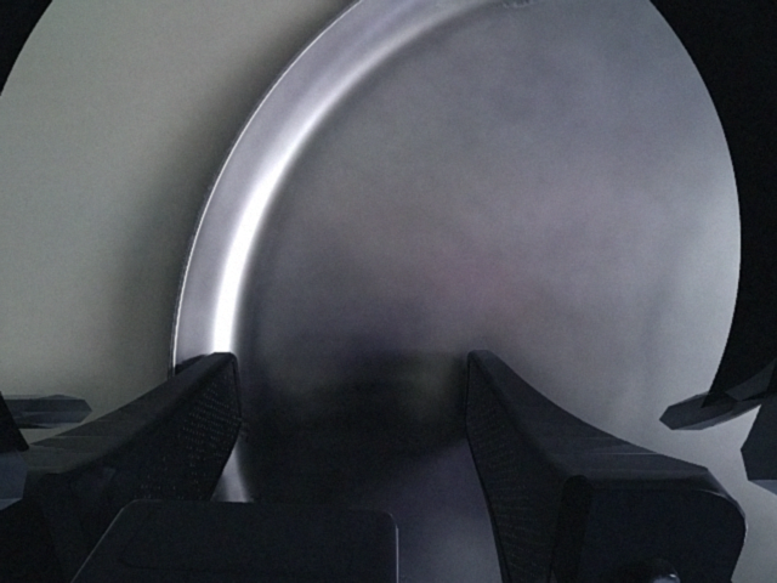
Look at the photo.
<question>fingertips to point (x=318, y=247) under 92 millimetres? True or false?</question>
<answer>true</answer>
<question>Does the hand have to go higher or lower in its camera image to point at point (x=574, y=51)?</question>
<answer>up</answer>
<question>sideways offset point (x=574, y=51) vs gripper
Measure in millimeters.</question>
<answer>right: 67</answer>
